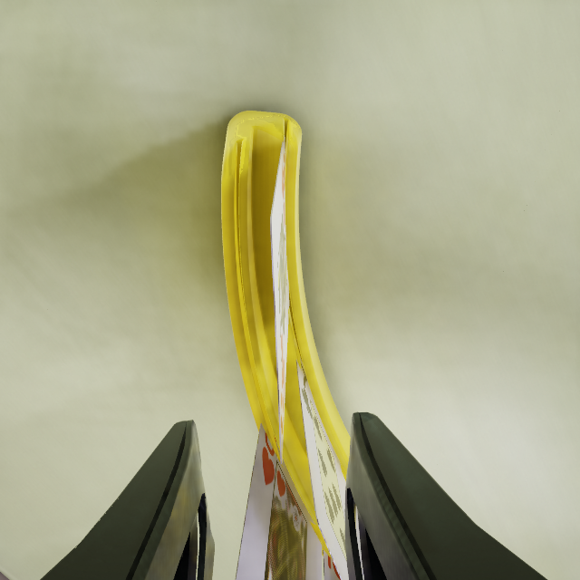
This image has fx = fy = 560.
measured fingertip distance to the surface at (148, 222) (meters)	0.13
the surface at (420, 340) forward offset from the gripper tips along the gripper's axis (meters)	0.12
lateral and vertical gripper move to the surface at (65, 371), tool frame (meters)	left by 0.08, down by 0.07
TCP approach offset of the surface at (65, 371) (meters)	0.12
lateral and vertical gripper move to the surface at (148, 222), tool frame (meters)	left by 0.04, down by 0.01
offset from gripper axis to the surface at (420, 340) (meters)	right by 0.06, down by 0.06
